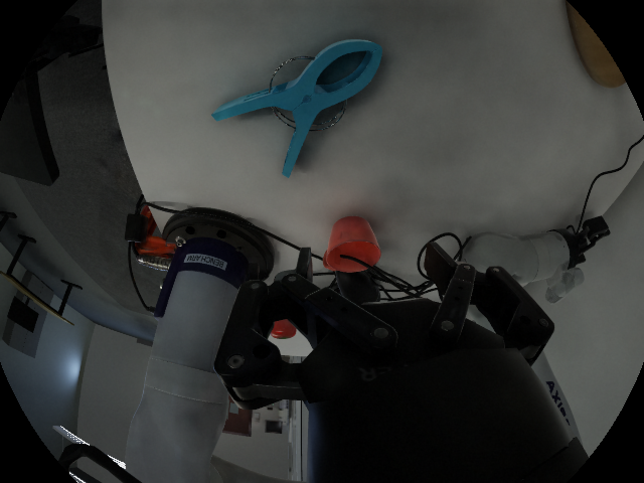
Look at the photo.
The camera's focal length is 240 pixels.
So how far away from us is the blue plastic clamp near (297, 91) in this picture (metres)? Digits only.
0.129
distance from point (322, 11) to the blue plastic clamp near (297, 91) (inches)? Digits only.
2.4
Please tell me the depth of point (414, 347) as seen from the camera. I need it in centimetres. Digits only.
7.4
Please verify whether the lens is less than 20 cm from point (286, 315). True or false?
true
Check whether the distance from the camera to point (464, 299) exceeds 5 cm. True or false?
true
